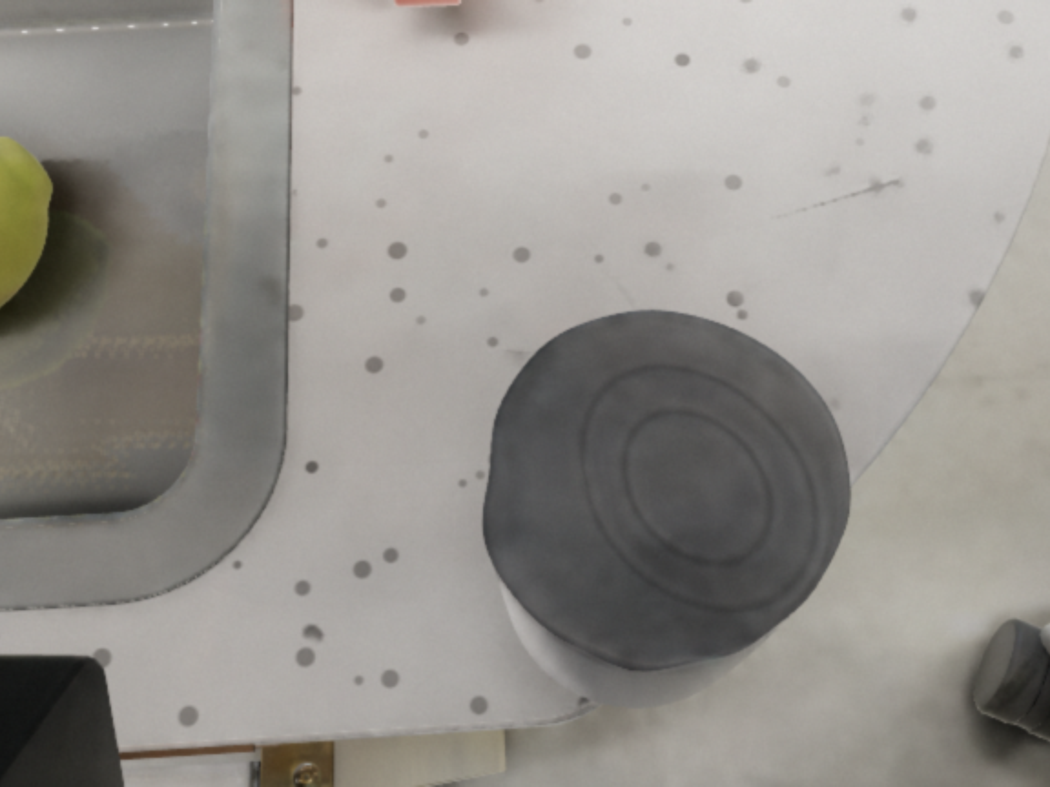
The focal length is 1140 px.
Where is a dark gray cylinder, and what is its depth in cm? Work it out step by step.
Location: (644, 421)
Opposite edges: (516, 631), (786, 360)
Size in pixels = √((786 − 516)² + (631 − 360)²) = 383 px
Physical size ≈ 4.6 cm
Depth = focal length × physical size / size in pixels = 1140 × 4.6 / 383 = 13.7 cm
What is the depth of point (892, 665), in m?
0.730
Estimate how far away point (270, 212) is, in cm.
20.9
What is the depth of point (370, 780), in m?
0.223
